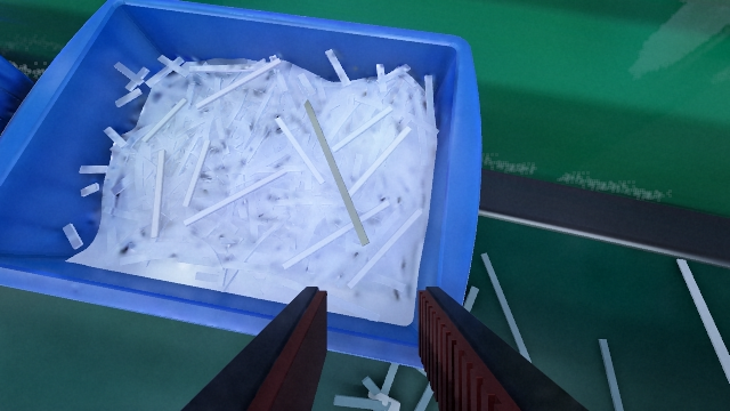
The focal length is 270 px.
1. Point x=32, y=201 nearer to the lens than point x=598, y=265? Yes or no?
Yes
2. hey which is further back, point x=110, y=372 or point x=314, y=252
Point x=110, y=372
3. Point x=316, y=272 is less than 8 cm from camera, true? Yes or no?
No
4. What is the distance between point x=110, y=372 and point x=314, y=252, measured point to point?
16.6 cm
